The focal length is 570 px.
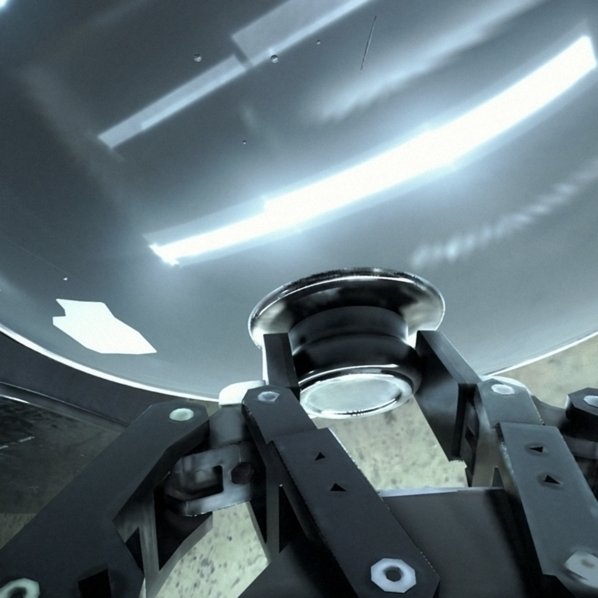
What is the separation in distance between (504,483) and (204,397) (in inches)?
8.04

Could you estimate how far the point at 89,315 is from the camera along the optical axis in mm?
178

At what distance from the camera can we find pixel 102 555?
0.080 metres

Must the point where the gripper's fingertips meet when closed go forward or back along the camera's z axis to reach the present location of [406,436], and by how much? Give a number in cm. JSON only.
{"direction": "forward", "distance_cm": 23.9}

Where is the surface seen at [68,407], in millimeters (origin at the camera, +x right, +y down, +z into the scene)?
(-137, 64, 339)

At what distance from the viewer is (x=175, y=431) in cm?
11.1

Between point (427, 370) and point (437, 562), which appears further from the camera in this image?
point (427, 370)

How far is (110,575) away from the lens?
77 mm

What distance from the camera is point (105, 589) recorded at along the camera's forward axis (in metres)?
0.078

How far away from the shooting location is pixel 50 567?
0.078 metres

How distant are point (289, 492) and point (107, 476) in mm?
31

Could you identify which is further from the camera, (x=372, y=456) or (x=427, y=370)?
(x=372, y=456)

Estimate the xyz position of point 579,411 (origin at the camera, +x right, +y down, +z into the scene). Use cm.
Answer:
(6.0, 2.4, 12.2)

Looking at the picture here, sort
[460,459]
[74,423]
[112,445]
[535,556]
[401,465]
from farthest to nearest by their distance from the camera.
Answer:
[401,465] → [74,423] → [460,459] → [112,445] → [535,556]

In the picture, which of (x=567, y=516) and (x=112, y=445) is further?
(x=112, y=445)

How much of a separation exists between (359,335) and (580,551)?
0.280 feet

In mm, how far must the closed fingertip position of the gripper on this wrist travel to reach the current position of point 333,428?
285

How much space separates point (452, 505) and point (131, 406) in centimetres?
31.7

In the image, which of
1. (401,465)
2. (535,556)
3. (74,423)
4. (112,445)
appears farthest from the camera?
(401,465)

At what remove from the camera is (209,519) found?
0.122m

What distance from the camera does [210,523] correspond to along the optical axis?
12.3cm

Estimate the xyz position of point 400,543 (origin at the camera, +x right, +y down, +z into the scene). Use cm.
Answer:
(1.4, 3.3, 7.7)

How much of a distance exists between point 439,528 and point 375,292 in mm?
80

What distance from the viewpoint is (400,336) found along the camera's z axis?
165mm

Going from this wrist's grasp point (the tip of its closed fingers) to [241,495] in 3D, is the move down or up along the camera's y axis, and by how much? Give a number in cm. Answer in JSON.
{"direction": "down", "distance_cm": 2.3}

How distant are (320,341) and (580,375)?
0.277 meters

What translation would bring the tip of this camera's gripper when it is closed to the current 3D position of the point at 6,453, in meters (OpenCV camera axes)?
(-0.214, 0.086, 0.214)
